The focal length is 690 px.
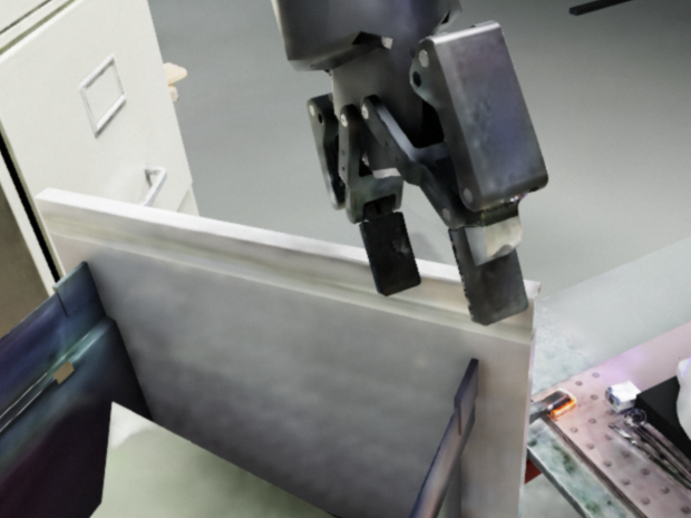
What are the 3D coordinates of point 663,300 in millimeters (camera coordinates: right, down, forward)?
(430, 55, 960)

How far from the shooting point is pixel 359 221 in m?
0.34

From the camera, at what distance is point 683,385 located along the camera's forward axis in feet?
2.50

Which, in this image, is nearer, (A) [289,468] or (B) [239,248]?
(B) [239,248]

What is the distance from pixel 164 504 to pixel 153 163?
1.467ft

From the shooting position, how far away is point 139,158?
79.1 cm

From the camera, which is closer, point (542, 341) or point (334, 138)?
point (334, 138)

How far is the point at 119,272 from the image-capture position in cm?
53.3

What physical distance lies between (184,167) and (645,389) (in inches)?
25.18

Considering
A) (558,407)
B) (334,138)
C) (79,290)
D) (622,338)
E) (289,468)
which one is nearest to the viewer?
(334,138)

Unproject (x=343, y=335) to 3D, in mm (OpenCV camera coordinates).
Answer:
(-1, 51, 462)

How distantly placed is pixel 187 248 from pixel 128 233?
5.3cm

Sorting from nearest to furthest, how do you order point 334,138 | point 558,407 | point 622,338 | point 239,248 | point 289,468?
point 334,138 < point 239,248 < point 289,468 < point 558,407 < point 622,338

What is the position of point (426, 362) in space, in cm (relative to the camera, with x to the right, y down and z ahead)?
(5.1, 6.5, 44.3)

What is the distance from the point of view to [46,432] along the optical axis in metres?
0.53

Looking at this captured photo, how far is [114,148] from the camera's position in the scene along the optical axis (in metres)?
0.73

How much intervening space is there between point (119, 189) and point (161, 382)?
0.24m

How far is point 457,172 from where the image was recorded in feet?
0.76

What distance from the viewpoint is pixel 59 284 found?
522 millimetres

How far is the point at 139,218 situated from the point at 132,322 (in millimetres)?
120

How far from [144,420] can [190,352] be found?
7.0 centimetres

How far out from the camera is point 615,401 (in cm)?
79.6
